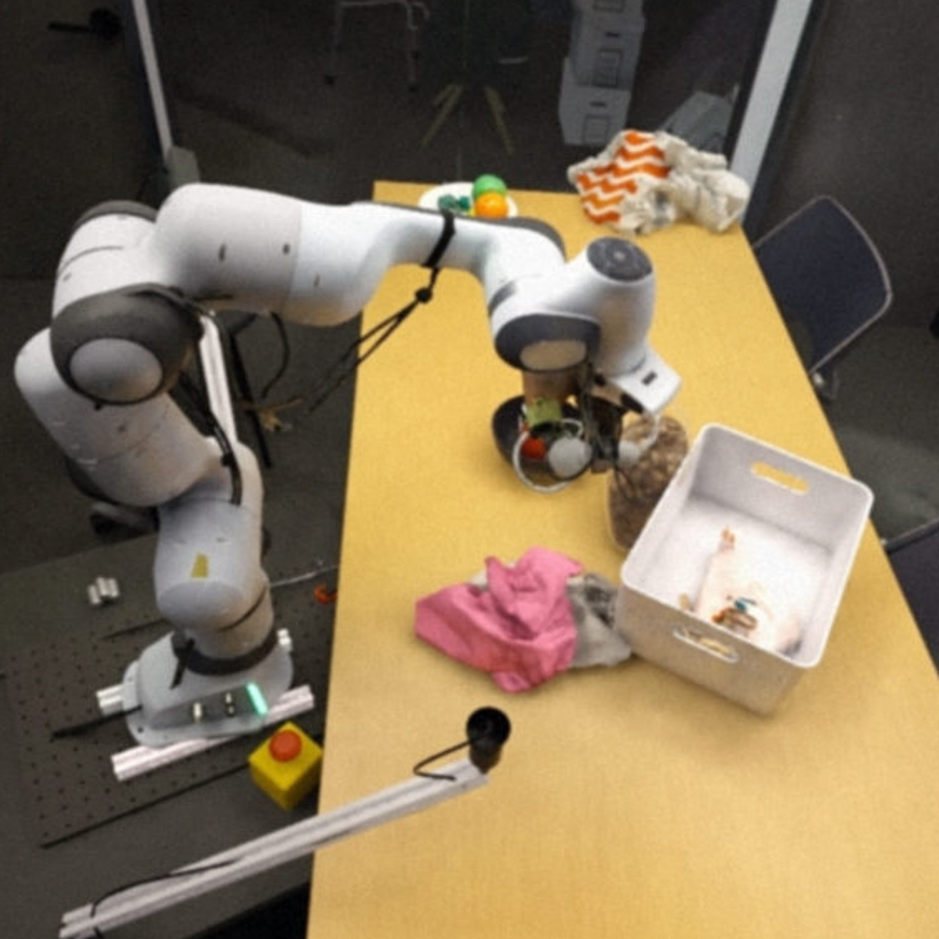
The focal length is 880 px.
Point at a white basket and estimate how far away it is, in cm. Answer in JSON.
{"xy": [803, 555], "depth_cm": 149.0}
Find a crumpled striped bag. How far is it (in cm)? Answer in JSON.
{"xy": [685, 182], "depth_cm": 210.6}
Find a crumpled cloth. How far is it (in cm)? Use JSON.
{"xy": [515, 643], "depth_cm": 120.0}
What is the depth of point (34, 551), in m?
2.442
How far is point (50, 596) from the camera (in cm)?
135.8
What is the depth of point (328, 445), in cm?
288.0
